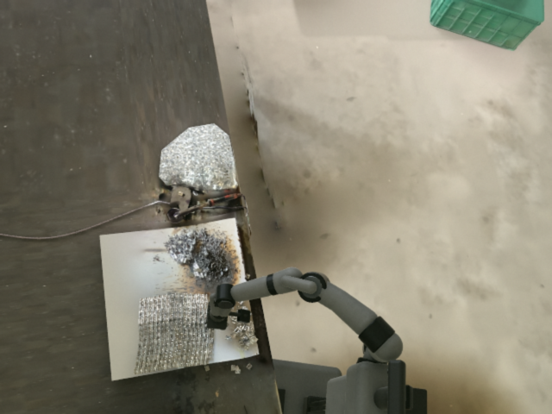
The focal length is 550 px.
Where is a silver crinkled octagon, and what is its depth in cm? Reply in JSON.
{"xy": [210, 148], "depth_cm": 218.6}
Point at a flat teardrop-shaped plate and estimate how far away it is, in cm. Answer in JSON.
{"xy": [184, 203], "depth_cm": 209.8}
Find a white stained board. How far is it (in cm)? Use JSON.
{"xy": [198, 271], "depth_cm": 198.7}
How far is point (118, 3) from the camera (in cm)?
238.3
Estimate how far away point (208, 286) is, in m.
1.98
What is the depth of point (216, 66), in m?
2.37
